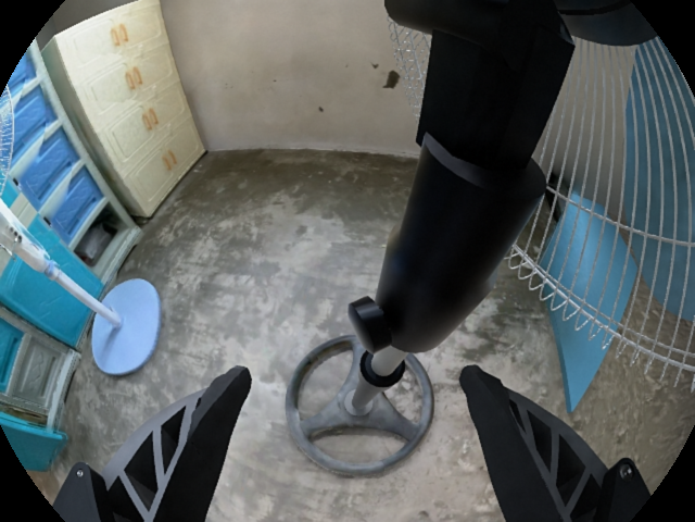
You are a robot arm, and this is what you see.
[request] quick q: the spot at pixel (449, 257) under 0.1 metres from the cam? Return a boolean.
[reply] True
[request] Need depth of the spot at pixel (418, 261) from the camera. (in m) Digits only.
[reply] 0.092
[request] How much distance separates the camera from the fan stand at pixel (441, 269) in m? Digits only.
[reply] 0.086
[request] What's the camera depth reading for the spot at pixel (222, 425) in m? Digits only.
[reply] 0.065
[request] checking depth order, the spot at pixel (315, 457) or the spot at pixel (139, 285) nearer the camera?
[reply] spot at pixel (315, 457)
